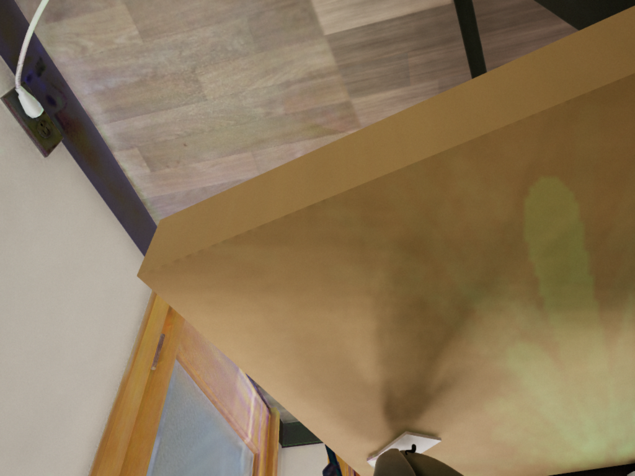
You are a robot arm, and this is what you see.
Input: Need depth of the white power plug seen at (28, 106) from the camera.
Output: about 72.3 centimeters
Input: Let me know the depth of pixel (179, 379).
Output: about 113.3 centimeters
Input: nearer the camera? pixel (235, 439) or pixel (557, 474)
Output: pixel (557, 474)
